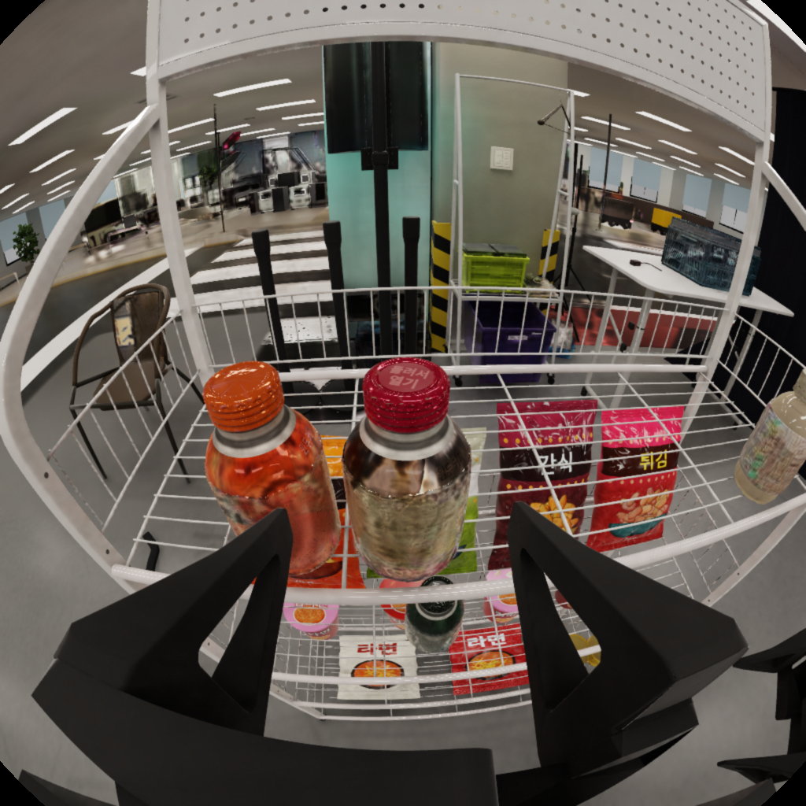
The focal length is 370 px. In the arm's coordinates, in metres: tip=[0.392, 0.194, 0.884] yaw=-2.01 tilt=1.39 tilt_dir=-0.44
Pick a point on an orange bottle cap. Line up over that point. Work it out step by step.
Orange bottle cap: at (246, 397)
Spot straight below the gripper: (405, 725)
Gap right in the image: about -0.064 m
Gap up in the image: about 0.053 m
Image right, in the arm's axes = (cos(yaw), sin(yaw)) = (cos(-2.01), sin(-2.01)) = (-0.425, -0.905)
Image up, in the arm's axes = (-sin(yaw), cos(yaw)) = (0.905, -0.425)
Move = gap right * image right + gap up * image up = -0.064 * (-0.425, -0.905) + 0.053 * (0.905, -0.425) = (0.075, 0.035) m
New position = tip + move = (0.392, 0.194) + (0.075, 0.035) = (0.467, 0.229) m
Length of the move = sqrt(0.075^2 + 0.035^2) = 0.083 m
Lined up to begin with (within 0.02 m)? 0.083 >= 0.02, so no
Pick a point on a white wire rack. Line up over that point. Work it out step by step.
White wire rack: at (17, 441)
Spot straight below the gripper: (405, 725)
Gap right in the image: about -0.208 m
Gap up in the image: about 0.020 m
Image right, in the arm's axes = (cos(yaw), sin(yaw)) = (cos(-2.01), sin(-2.01)) = (-0.425, -0.905)
Image up, in the arm's axes = (-sin(yaw), cos(yaw)) = (0.905, -0.425)
Move = gap right * image right + gap up * image up = -0.208 * (-0.425, -0.905) + 0.020 * (0.905, -0.425) = (0.106, 0.180) m
New position = tip + move = (0.392, 0.194) + (0.106, 0.180) = (0.498, 0.374) m
Length of the move = sqrt(0.106^2 + 0.180^2) = 0.209 m
Lined up to begin with (within 0.02 m)? 0.209 >= 0.02, so no
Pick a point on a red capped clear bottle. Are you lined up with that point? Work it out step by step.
Red capped clear bottle: at (428, 471)
Spot straight below the gripper: (405, 725)
Gap right in the image: about 0.013 m
Gap up in the image: about 0.041 m
Image right, in the arm's axes = (cos(yaw), sin(yaw)) = (cos(-2.01), sin(-2.01)) = (-0.425, -0.905)
Image up, in the arm's axes = (-sin(yaw), cos(yaw)) = (0.905, -0.425)
Move = gap right * image right + gap up * image up = 0.013 * (-0.425, -0.905) + 0.041 * (0.905, -0.425) = (0.032, -0.029) m
New position = tip + move = (0.392, 0.194) + (0.032, -0.029) = (0.424, 0.165) m
Length of the move = sqrt(0.032^2 + (-0.029)^2) = 0.043 m
Lined up (within 0.02 m)? 0.043 >= 0.02, so no
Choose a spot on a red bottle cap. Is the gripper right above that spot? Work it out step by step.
Red bottle cap: at (417, 397)
Spot straight below the gripper: (405, 725)
Gap right in the image: about 0.007 m
Gap up in the image: about 0.051 m
Image right, in the arm's axes = (cos(yaw), sin(yaw)) = (cos(-2.01), sin(-2.01)) = (-0.425, -0.905)
Image up, in the arm's axes = (-sin(yaw), cos(yaw)) = (0.905, -0.425)
Move = gap right * image right + gap up * image up = 0.007 * (-0.425, -0.905) + 0.051 * (0.905, -0.425) = (0.043, -0.028) m
New position = tip + move = (0.392, 0.194) + (0.043, -0.028) = (0.435, 0.166) m
Length of the move = sqrt(0.043^2 + (-0.028)^2) = 0.051 m
Lined up (within 0.02 m)? 0.051 >= 0.02, so no
